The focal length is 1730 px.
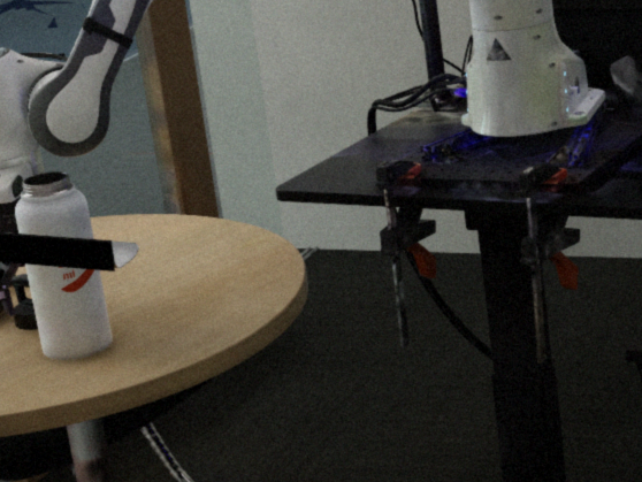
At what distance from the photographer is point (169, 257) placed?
2553 millimetres

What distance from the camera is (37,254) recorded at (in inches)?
75.55

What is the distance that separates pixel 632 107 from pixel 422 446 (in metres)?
1.059

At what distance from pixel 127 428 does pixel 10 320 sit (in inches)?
14.62

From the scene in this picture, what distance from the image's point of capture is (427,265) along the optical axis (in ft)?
7.870

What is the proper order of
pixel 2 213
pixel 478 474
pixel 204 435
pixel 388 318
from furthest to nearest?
pixel 388 318
pixel 204 435
pixel 478 474
pixel 2 213

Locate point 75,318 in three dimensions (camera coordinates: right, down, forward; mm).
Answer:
(-310, 98, 2193)

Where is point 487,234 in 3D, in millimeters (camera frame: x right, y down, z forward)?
(226, -9, 2345)

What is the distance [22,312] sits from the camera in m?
2.343

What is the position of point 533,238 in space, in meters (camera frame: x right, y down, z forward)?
(0.270, -0.003, 2.189)

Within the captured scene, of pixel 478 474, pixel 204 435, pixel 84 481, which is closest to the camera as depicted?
pixel 84 481

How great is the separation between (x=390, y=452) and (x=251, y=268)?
39.36 inches

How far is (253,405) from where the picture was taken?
365.6 cm

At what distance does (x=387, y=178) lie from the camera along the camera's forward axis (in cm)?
227.3

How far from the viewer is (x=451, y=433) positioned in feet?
11.159

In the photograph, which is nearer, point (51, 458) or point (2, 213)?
point (2, 213)

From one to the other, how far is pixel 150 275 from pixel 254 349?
31.9 centimetres

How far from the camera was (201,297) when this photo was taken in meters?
2.370

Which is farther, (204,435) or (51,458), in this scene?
(204,435)

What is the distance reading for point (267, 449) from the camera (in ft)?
11.292

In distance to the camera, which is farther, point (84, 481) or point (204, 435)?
point (204, 435)

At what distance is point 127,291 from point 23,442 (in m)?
0.326

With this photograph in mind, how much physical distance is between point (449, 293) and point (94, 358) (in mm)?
2017
